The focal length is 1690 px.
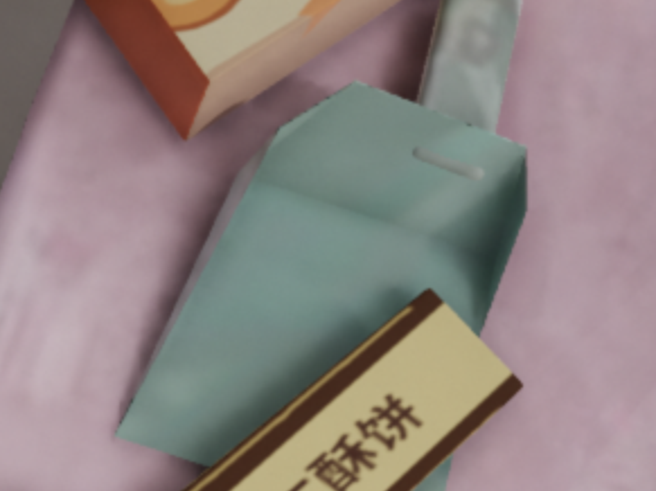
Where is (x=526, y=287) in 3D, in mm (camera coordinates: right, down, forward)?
(73, 15, 624)

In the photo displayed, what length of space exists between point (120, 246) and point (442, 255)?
0.385ft

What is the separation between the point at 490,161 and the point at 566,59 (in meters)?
0.085

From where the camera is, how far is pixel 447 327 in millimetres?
586

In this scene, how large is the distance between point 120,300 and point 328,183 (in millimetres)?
87

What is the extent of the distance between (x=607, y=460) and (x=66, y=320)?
19.8 centimetres

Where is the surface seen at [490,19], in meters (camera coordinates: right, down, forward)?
(0.060, -0.084, 0.637)

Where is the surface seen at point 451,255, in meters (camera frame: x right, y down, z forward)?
(0.045, 0.004, 0.618)

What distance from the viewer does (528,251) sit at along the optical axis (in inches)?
24.79

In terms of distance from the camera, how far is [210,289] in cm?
58.8

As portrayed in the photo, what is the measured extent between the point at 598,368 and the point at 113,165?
19.0cm

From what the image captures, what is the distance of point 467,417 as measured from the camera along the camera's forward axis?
575mm

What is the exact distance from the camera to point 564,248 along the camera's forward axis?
2.080 feet

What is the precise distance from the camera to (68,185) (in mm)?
593

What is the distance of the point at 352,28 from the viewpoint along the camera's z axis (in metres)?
0.639

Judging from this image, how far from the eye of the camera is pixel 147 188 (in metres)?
0.600

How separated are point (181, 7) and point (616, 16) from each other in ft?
0.642

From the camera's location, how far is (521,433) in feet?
1.969
